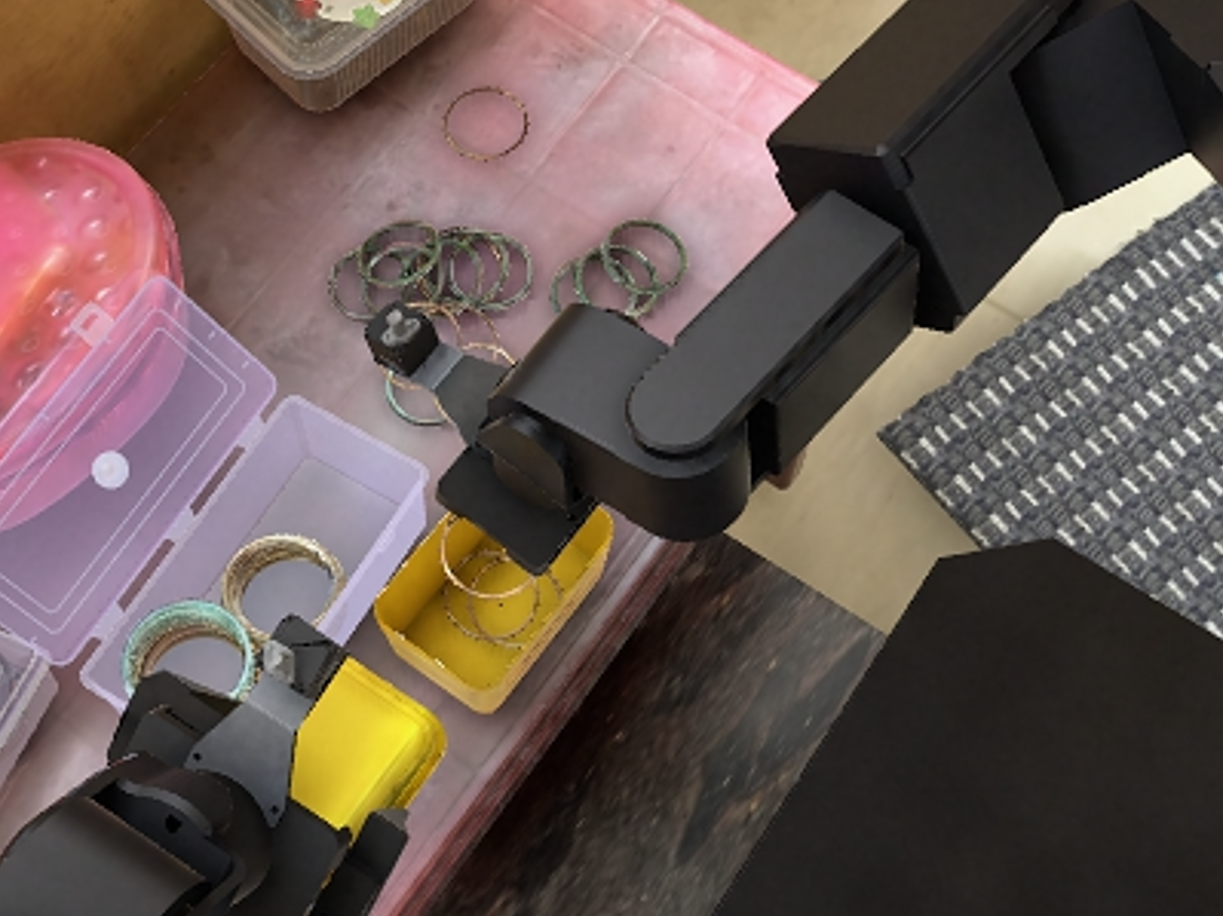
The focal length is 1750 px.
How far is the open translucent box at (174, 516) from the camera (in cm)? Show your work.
True size ≈ 19.6 cm
Endpoints: (67, 664), (275, 378)
Size in the image = √((275 - 67)² + (664 - 378)²) = 354 px
Distance = focal length · true size / size in the image = 1750 · 19.6 / 354 = 96.9 cm
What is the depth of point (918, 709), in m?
1.225
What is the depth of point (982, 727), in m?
1.221
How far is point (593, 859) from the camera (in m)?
1.412
